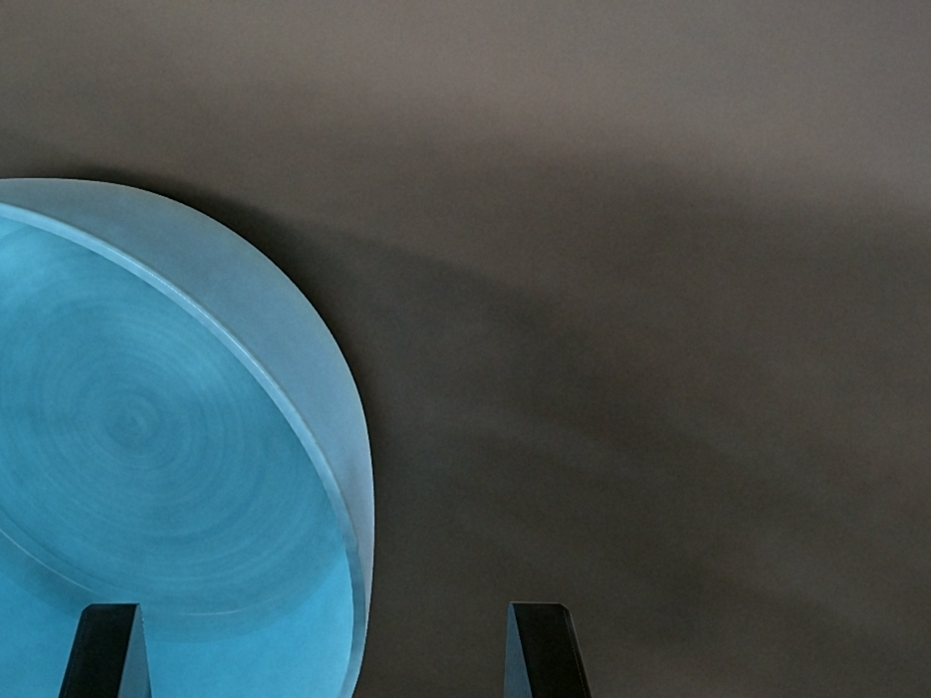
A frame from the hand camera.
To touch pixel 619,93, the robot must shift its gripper 4.2 centimetres right, 6.1 centimetres up and 5.6 centimetres forward.
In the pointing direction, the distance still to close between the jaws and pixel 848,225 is 4.6 centimetres.
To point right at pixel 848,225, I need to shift 7.6 centimetres right and 4.4 centimetres up.
